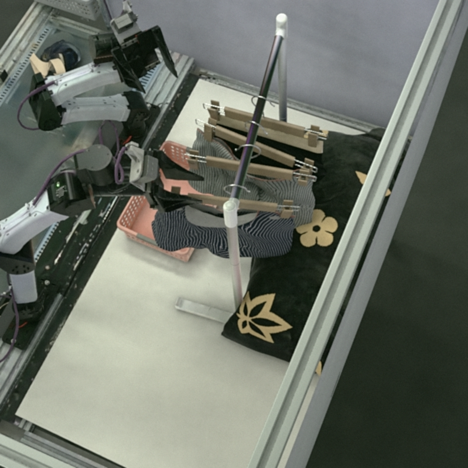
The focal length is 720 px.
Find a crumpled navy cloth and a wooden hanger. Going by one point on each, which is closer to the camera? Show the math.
Crumpled navy cloth: pixel (60, 63), depth ≈ 216.0 cm
Wooden hanger: pixel (243, 205), depth ≈ 148.9 cm
Comparison: 148.9 < 216.0
Answer: wooden hanger
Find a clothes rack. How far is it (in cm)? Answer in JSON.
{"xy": [276, 53], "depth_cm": 154.9}
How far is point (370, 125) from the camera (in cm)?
211.2
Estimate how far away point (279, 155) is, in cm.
152.8
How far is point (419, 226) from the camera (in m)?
2.776
